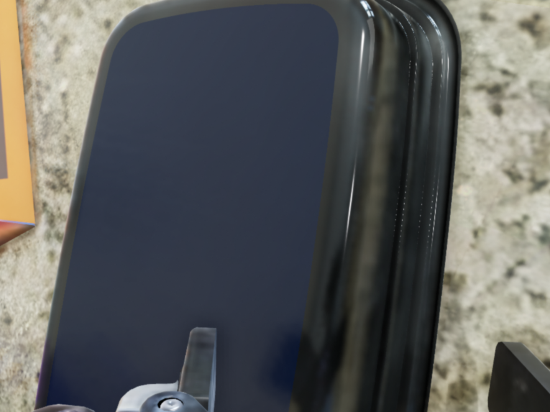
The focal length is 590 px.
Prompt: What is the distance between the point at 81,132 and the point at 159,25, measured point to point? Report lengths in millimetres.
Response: roughly 96 mm

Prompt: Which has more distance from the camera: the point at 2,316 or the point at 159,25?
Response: the point at 2,316

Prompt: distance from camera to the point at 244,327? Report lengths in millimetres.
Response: roughly 177 mm

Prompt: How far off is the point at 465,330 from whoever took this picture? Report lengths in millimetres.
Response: roughly 186 mm

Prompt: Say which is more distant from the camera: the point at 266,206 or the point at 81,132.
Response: the point at 81,132

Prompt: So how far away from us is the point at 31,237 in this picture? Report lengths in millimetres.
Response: roughly 295 mm

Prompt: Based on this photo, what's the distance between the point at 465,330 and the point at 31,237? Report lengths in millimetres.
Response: roughly 215 mm

